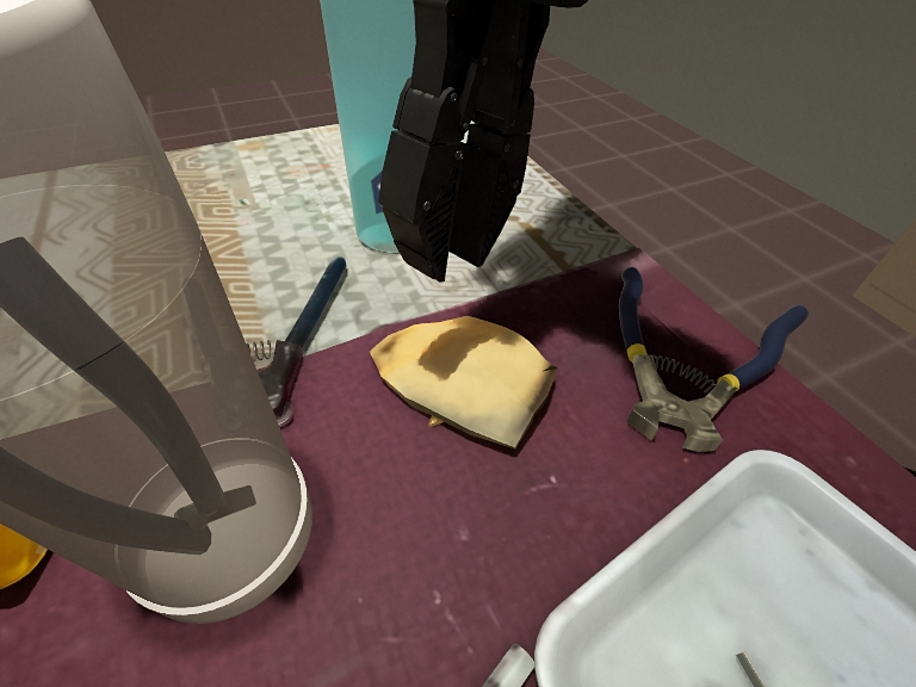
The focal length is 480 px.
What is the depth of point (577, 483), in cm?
31.2
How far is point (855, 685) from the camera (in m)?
0.24
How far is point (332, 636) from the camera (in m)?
0.25
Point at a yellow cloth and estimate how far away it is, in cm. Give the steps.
Position in the image: (447, 360)
Endpoints: (372, 348), (546, 400)
Apparent size = sqrt((546 - 372)^2 + (400 - 348)^2) = 182 px
Physical size ≈ 13.7 cm
Distance = focal length * physical size / apparent size = 480 * 13.7 / 182 = 36.1 cm
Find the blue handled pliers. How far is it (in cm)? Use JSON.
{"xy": [655, 402], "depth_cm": 33.9}
